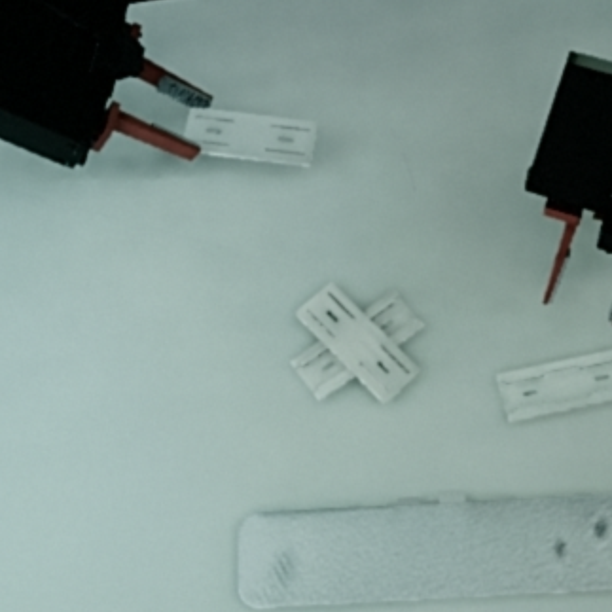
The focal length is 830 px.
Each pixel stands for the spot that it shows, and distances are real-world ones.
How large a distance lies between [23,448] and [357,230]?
329 mm

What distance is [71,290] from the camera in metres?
0.718

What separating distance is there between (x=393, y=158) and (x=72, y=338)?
0.318 meters

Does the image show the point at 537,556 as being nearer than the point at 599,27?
Yes

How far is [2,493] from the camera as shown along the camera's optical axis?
65.0cm

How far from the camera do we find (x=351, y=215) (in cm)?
73.2

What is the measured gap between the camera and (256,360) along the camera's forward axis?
68.3cm

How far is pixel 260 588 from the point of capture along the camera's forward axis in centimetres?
60.1

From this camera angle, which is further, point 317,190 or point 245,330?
point 317,190

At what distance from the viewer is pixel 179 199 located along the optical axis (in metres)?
0.748

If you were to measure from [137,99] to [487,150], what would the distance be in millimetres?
322

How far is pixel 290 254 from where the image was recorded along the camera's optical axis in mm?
720

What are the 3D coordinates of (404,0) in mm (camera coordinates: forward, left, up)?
(822, -95, 287)

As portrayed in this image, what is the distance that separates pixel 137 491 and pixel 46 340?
153mm

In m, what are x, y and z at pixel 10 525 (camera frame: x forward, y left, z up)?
(0.640, 0.229, -0.171)

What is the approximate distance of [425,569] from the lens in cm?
59.8
